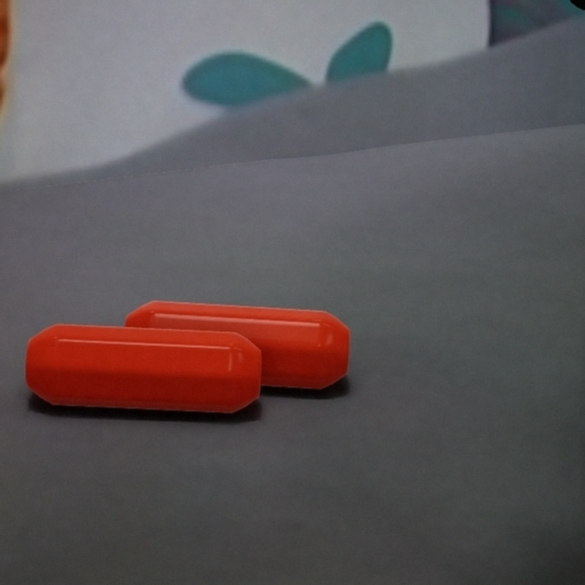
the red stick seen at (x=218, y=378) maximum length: 5.4 cm
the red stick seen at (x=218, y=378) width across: 1.9 cm
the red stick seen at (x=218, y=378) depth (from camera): 44.2 cm
